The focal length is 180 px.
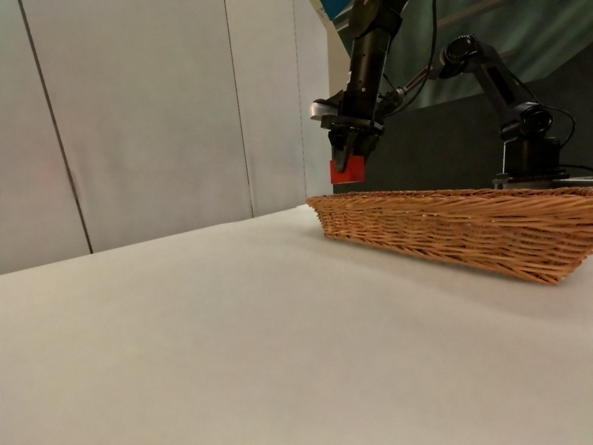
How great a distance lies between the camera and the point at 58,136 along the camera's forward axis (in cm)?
29.4

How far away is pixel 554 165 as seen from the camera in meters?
0.486

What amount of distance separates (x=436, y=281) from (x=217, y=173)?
1.808ft

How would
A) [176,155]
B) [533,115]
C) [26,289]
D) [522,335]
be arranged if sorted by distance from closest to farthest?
1. [522,335]
2. [26,289]
3. [176,155]
4. [533,115]

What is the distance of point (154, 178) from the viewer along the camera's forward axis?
15.93 inches

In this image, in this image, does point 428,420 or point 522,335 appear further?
point 522,335

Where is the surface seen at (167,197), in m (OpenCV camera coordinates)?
(-0.299, -0.058, 0.428)

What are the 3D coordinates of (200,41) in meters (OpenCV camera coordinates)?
(-0.252, -0.476, 0.484)

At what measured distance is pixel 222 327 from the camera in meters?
0.122

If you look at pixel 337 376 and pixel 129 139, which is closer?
pixel 337 376

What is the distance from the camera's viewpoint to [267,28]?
696mm

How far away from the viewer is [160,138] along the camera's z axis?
0.412 meters

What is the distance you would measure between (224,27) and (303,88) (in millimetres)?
463

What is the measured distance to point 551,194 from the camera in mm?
218

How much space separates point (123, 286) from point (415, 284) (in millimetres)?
283

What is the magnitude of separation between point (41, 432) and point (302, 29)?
4.328 ft

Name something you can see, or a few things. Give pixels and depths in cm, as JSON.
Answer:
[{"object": "red cube", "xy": [353, 163], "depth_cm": 36.1}, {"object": "brown wicker basket", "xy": [522, 236], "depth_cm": 13.7}]

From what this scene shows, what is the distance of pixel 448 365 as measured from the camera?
0.086m
